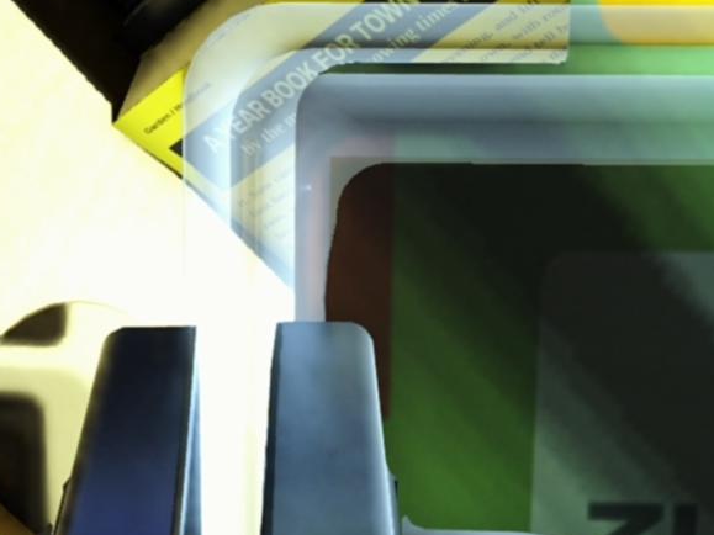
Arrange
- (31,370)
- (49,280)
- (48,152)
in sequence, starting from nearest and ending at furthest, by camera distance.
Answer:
(31,370)
(49,280)
(48,152)

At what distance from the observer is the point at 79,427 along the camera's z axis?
0.23 m

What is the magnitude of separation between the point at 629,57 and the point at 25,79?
0.791 feet

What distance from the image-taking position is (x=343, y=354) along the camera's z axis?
0.307 feet

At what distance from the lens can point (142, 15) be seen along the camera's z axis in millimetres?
356

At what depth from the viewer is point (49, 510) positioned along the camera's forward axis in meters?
0.23

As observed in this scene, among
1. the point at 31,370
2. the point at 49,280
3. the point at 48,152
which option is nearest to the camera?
the point at 31,370

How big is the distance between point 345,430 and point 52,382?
157 mm

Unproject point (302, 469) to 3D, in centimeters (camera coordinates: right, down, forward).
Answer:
(-0.3, 1.1, 7.7)

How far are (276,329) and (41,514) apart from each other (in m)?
0.15

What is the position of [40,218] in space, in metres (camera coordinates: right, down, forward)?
(-0.066, -0.010, 0.290)

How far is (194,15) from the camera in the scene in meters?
0.35

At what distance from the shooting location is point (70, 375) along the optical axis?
23.1 centimetres

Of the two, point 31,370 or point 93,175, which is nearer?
point 31,370

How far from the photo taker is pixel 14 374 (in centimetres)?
22.8

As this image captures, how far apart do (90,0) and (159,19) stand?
2.9 centimetres

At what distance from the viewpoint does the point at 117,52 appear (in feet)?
1.21

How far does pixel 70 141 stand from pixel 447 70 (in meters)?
0.23

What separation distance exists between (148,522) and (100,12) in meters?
0.32

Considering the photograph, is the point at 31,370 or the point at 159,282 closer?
the point at 31,370

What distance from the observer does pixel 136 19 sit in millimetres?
357

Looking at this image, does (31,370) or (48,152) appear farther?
(48,152)

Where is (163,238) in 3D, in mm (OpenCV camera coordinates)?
(-45, -7, 328)
